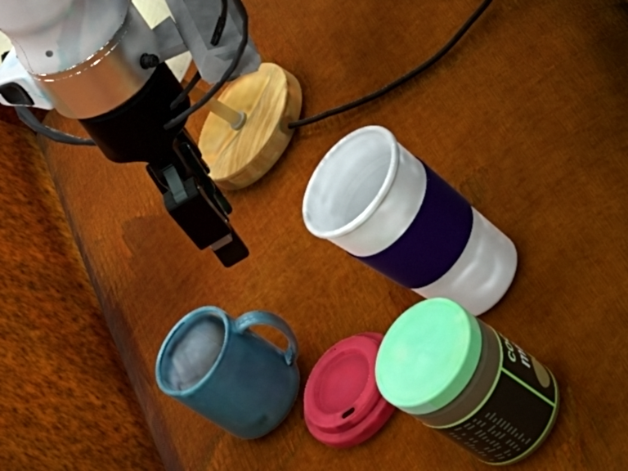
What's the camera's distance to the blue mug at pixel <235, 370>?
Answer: about 5.7ft
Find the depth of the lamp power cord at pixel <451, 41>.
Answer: about 6.2ft
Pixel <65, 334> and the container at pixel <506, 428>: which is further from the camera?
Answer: pixel <65, 334>
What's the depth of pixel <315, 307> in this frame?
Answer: about 6.0ft
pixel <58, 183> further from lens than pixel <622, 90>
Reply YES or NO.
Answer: YES
